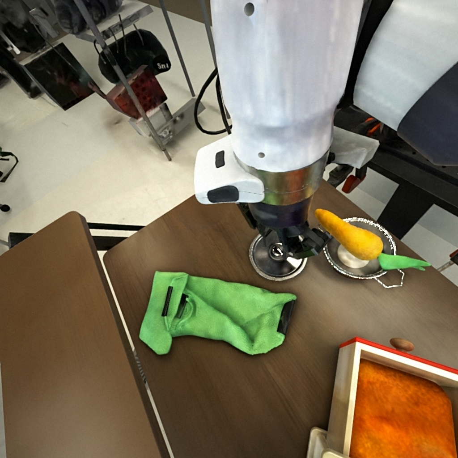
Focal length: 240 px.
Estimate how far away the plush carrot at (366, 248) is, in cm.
35.1
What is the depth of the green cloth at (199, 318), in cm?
38.0
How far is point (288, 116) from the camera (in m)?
0.151
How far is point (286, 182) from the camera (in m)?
0.202
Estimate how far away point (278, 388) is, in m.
0.330
